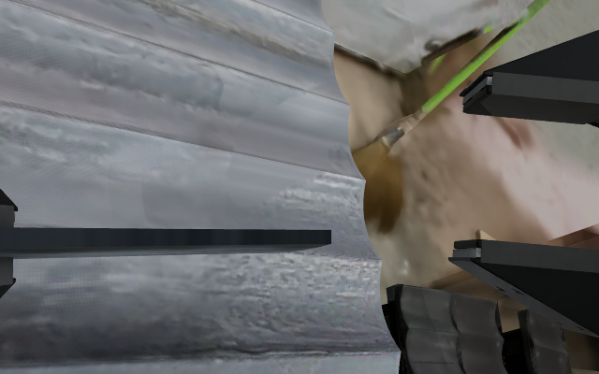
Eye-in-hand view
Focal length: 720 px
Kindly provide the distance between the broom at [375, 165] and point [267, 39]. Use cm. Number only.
123.3

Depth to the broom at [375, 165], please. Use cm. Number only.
171.9

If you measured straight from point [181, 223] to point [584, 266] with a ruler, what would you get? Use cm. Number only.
24.5

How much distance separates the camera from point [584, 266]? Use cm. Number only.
18.8

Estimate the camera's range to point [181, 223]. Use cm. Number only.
39.0

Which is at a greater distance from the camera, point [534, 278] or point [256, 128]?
point [256, 128]

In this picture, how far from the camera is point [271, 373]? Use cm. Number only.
39.3

